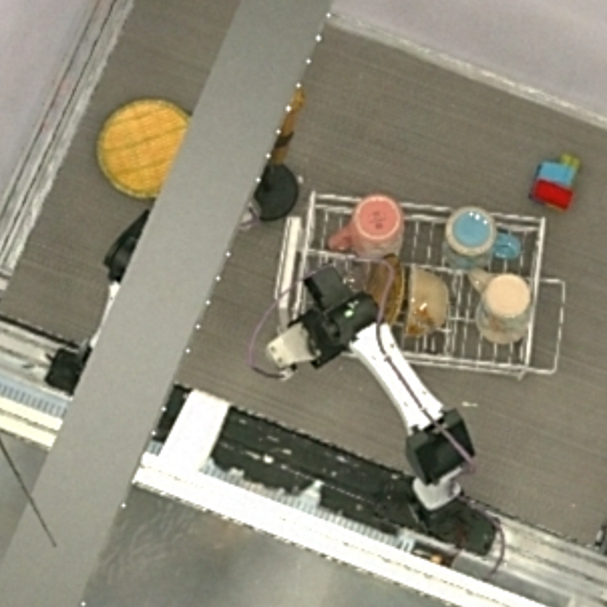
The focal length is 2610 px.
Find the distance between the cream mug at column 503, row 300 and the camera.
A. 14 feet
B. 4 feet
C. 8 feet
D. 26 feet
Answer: A.
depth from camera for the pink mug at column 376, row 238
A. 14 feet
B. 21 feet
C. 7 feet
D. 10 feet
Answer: A.
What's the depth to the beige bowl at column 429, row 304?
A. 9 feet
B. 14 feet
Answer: B.
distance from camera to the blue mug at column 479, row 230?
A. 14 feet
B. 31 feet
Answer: A.
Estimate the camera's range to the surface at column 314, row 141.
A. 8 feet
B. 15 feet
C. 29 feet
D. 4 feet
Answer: B.
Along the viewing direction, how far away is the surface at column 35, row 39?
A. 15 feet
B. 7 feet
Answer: A.
